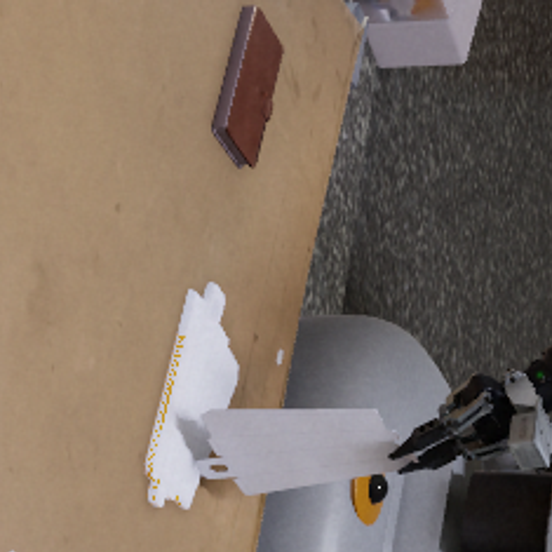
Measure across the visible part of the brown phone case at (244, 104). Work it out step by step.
True size ≈ 17.3 cm
Edges: (231, 159), (267, 18)
Size in pixels = √((267 − 231)² + (159 − 18)²) = 146 px
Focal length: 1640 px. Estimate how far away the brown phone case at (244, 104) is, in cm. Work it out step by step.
Depth = focal length × true size ÷ size in pixels = 1640 × 17.3 ÷ 146 = 194.3 cm
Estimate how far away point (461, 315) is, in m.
3.19
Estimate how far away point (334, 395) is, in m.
2.03
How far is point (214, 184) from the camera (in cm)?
180.1
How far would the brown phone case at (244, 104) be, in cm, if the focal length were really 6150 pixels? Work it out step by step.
Depth = focal length × true size ÷ size in pixels = 6150 × 17.3 ÷ 146 = 728.7 cm
